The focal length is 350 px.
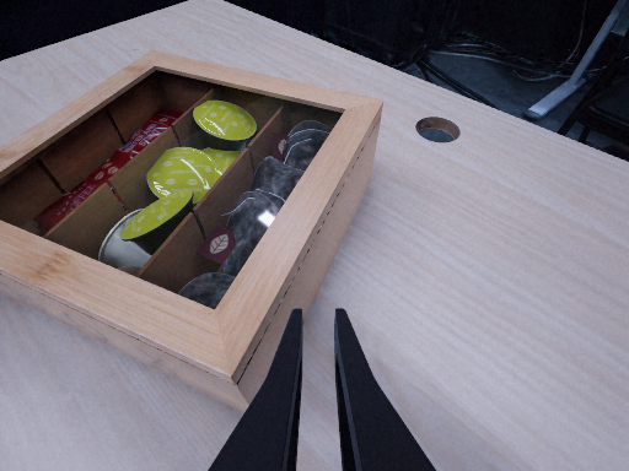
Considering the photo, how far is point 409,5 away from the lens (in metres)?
1.48

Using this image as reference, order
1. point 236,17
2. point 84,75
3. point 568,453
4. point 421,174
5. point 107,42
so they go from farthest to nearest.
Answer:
point 236,17 → point 107,42 → point 84,75 → point 421,174 → point 568,453

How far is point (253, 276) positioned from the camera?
0.17 metres

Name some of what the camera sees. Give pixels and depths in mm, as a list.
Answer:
- wooden tea box (178, 152): 241 mm

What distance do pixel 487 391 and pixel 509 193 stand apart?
194 millimetres

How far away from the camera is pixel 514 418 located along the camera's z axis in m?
0.21

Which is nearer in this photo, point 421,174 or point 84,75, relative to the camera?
point 421,174

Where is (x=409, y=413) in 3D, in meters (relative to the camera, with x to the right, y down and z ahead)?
(0.059, 0.110, 0.213)

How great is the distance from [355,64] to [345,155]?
1.054ft

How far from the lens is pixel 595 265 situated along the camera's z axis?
0.28 m

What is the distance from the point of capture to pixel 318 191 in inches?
8.29

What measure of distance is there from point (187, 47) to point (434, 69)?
5.037 ft

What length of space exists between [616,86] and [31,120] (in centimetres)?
123.1

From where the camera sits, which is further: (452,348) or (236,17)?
(236,17)

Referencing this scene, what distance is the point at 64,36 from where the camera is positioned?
1.09 m

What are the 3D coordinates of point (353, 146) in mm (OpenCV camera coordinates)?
(27, -61, 237)

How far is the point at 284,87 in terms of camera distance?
11.24 inches

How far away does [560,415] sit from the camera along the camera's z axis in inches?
8.37
